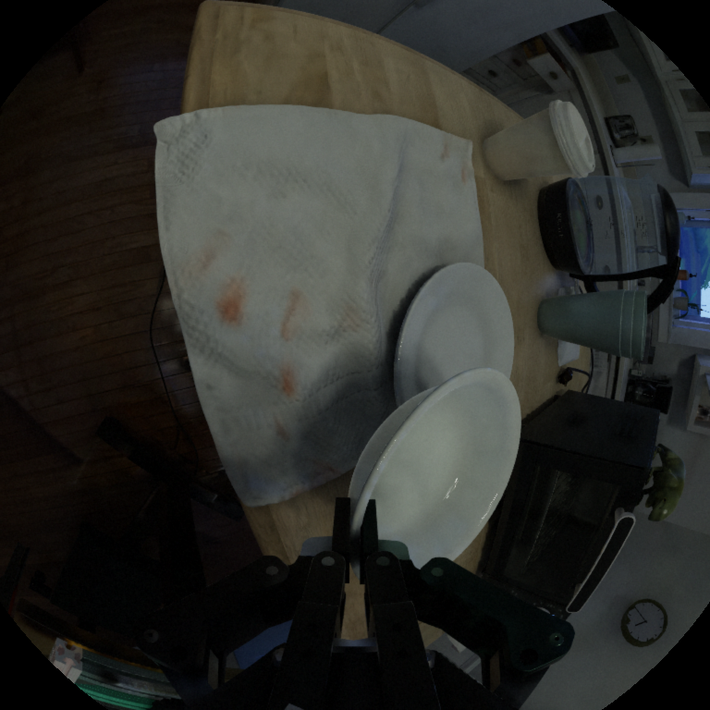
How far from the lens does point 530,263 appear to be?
34.5cm

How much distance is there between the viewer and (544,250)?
0.372 metres

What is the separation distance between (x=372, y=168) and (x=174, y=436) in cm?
108.1

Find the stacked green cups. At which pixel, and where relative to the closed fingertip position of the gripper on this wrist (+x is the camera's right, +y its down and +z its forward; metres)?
(593, 316), offset (0.297, -0.124, 0.154)

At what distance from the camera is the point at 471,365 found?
0.279m

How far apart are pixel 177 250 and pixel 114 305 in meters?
0.935

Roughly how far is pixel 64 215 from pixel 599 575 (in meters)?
1.545

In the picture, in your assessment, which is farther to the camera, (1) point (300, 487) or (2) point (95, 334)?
(2) point (95, 334)

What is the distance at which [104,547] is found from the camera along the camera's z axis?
593mm

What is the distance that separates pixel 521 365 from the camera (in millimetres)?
359

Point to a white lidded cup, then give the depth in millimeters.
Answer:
(509, 152), 240 millimeters

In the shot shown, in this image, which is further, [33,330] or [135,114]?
[135,114]

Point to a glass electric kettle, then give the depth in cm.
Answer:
[634,234], 23.8 cm

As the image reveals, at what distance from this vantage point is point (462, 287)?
0.247m

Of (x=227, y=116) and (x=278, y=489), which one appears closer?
(x=227, y=116)

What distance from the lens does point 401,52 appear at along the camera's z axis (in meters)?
0.194

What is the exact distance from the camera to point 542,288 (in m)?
0.373

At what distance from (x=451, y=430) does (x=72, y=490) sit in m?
1.339

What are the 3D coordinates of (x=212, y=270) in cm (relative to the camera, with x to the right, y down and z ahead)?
(-8.0, -4.7, 14.9)

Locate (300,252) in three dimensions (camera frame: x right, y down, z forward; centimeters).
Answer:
(-3.4, -6.3, 17.5)
